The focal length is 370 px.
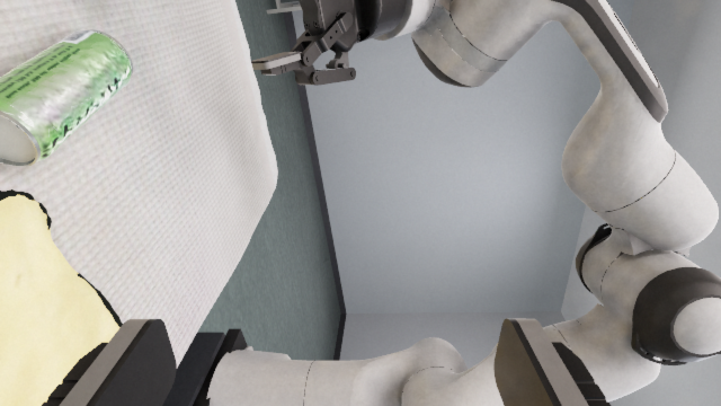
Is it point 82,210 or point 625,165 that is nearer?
point 82,210

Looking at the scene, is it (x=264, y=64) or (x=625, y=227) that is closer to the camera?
(x=264, y=64)

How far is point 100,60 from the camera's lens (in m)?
0.33

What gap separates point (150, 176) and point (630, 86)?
1.796ft

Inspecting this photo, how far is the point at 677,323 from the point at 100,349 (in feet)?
1.69

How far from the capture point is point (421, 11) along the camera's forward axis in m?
0.40

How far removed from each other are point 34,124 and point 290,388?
0.45 meters

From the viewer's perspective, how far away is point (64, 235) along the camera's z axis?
13.55 inches

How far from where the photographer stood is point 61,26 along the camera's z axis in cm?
35.1

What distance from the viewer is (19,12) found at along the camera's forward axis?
313mm

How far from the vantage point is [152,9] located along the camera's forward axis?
0.48 metres

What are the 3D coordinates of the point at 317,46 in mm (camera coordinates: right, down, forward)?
(-38, -138, 330)

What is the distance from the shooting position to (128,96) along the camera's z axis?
1.422ft

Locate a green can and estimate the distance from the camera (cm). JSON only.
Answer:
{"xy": [28, 117], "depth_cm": 26.2}

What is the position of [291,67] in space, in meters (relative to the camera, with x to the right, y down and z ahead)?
(-0.059, -0.116, 0.320)

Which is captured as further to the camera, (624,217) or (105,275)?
(624,217)

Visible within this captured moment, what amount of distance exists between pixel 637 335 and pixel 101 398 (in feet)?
1.76

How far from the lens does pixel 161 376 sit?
0.304 feet
